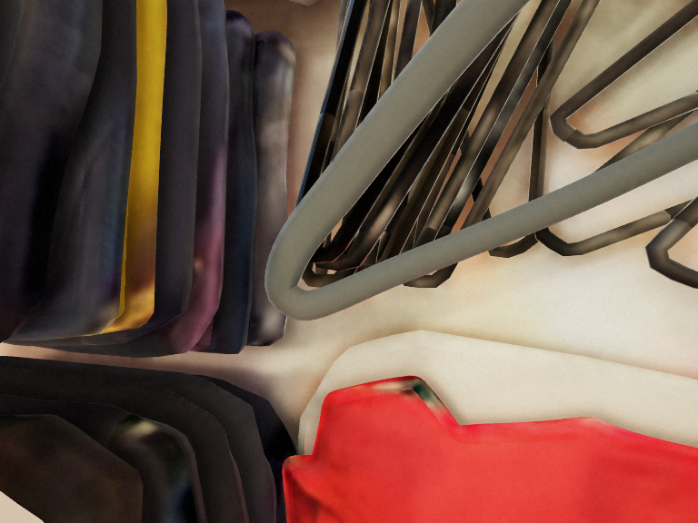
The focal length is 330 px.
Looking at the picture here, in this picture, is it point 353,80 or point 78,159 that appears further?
point 353,80

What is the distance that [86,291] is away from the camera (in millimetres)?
101

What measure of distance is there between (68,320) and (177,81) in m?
0.098

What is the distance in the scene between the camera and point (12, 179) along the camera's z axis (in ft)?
0.293

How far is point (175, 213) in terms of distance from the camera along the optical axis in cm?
13.1

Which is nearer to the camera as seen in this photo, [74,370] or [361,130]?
[361,130]

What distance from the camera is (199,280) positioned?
0.147 meters

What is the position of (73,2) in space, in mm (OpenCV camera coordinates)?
(-77, -73, 93)

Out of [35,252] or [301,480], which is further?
[301,480]

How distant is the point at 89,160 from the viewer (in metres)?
0.104

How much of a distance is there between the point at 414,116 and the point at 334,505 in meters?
0.182

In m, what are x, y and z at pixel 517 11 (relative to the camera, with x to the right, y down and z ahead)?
(0.055, -0.081, 0.107)

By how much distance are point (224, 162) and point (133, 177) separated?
0.052 m

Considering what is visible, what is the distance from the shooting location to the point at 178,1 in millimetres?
138

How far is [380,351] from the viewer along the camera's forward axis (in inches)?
6.81

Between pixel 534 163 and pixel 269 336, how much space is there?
0.165m

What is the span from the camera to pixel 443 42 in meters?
0.111
